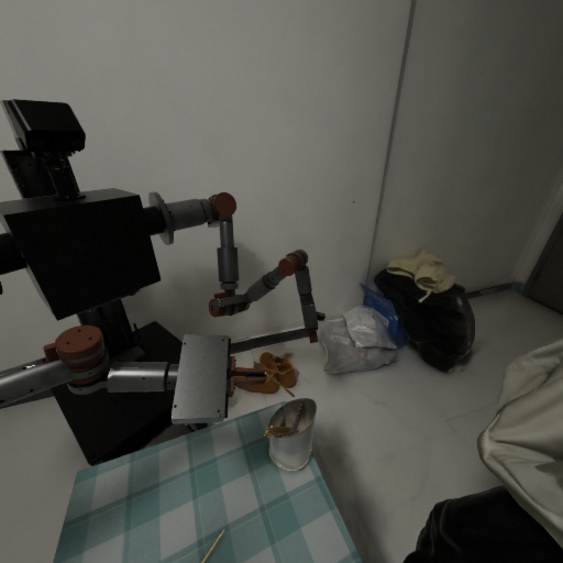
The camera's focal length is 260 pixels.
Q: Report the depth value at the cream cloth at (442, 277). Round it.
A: 147 cm.
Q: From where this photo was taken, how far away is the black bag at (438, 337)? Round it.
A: The depth is 142 cm.
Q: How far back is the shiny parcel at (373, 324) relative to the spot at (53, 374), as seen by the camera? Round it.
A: 121 cm behind.
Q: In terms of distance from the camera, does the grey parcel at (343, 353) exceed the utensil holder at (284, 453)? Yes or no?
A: Yes.
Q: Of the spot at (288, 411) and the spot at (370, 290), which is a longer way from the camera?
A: The spot at (370, 290) is farther.
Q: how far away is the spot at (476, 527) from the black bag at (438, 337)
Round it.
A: ~115 cm
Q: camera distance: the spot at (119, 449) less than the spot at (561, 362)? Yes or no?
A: No.
